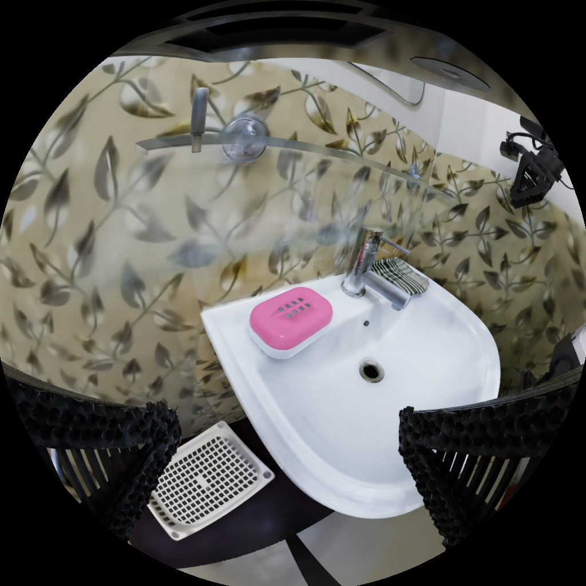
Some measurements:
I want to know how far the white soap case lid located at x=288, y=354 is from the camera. The range from the camera to the white soap case lid located at x=288, y=354 is 9.8 inches.
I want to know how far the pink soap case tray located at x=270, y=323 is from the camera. The range from the camera to the pink soap case tray located at x=270, y=323 is 9.7 inches.
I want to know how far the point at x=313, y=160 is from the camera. The range from the camera to the point at x=313, y=160 is 9.9 inches.
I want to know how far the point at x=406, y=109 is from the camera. The range from the camera to the point at x=406, y=109 is 10.0 inches.
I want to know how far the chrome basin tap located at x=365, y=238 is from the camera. The range from the camera to the chrome basin tap located at x=365, y=238 is 12.6 inches.
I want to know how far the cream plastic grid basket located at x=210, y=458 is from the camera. The range from the camera to the cream plastic grid basket located at x=210, y=458 is 12.8 inches.
